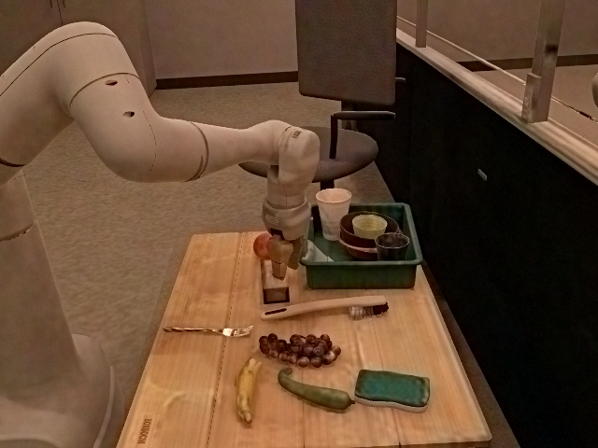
- Of the green curved vegetable at pixel column 330, row 394 and point column 258, row 351, which has the smaller depth?
= green curved vegetable at pixel column 330, row 394
- distance camera the metal utensil at pixel column 226, row 330
Report lengths in cm. Roughly is fine.
= 121
- How far away does point column 77, row 435 sit from the point where this was shot? Report lengths in cm. Roughly is fine.
= 124
- Is the yellow banana at pixel column 247, row 374 less than 40 centimetres out from the lens? Write 1 for yes and 0 for no.
= 0
- How much distance separates the camera from the dish brush at pixel column 370, row 306? Report lengths in cm. Roughly is fine.
= 124
